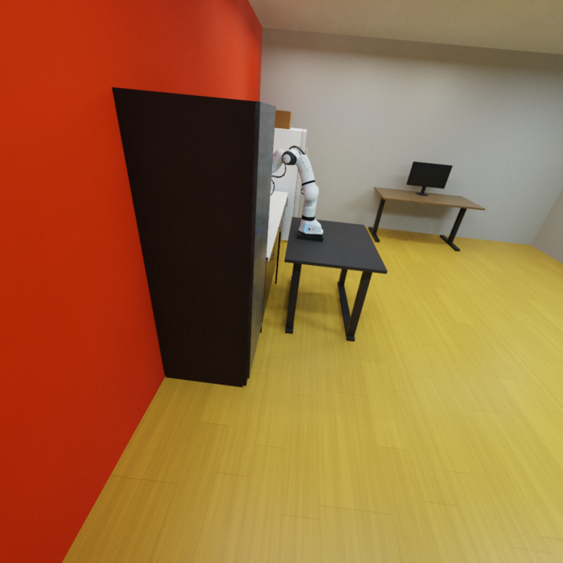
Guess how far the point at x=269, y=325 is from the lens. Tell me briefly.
2.59 meters or so.
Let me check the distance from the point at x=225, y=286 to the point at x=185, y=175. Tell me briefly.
About 0.60 meters.
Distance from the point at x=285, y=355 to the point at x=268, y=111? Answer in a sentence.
My estimate is 1.70 meters.
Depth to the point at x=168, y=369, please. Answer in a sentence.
It's about 1.96 meters away.
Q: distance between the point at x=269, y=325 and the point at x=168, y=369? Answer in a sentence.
My estimate is 0.94 meters.
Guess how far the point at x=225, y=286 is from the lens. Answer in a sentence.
The camera is 1.57 meters from the point at x=225, y=286.
